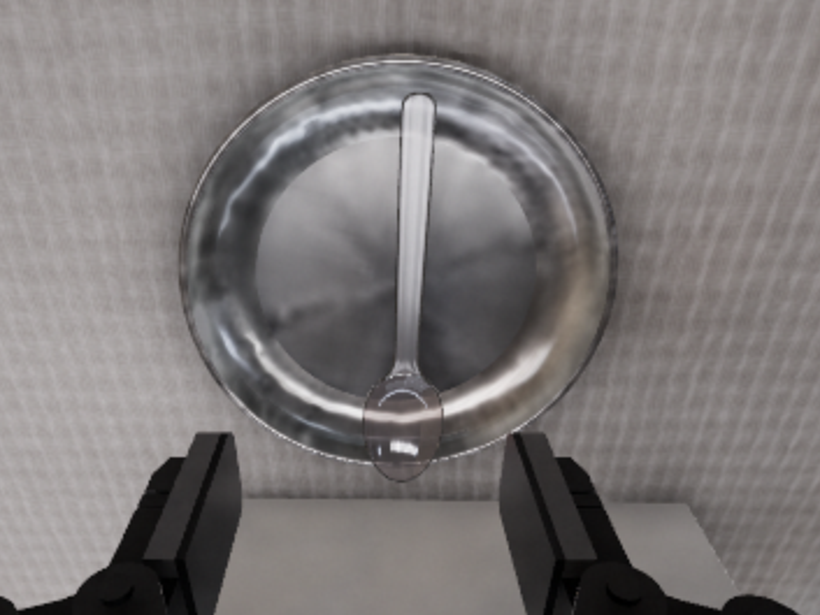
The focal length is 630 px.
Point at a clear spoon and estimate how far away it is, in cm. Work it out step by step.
Pixel: (398, 442)
Edge pixels: (403, 100), (403, 482)
Size in pixels = 482 - 100 = 382 px
True size ≈ 13.2 cm
Distance = focal length × true size / size in pixels = 630 × 13.2 / 382 = 21.8 cm
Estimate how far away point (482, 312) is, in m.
0.22
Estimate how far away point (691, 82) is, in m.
0.18
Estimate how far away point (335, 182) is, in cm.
19.7
